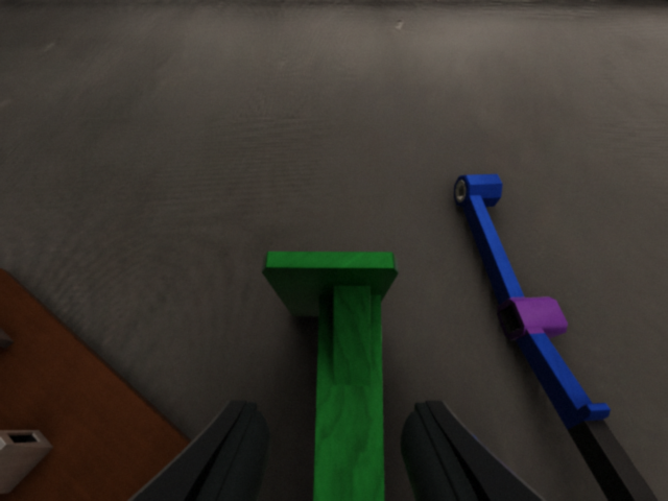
In the real scene, point (624, 290) and the pillar @ (342, 292) are separated by 18.3 centimetres, point to point.
From where the picture was taken, the pillar @ (342, 292) is about 10.5 centimetres away.
Along the camera's viewing axis, point (309, 330) is 15.5 centimetres out.
In the real scene, point (541, 450) and point (32, 487) are separated by 21.6 centimetres, point to point.
From the lens, point (188, 3) is about 41.5 centimetres away.
The scene depth at point (32, 487) is 11.2 centimetres.
Between point (581, 483) and point (624, 290), the one closer to the camera is point (581, 483).
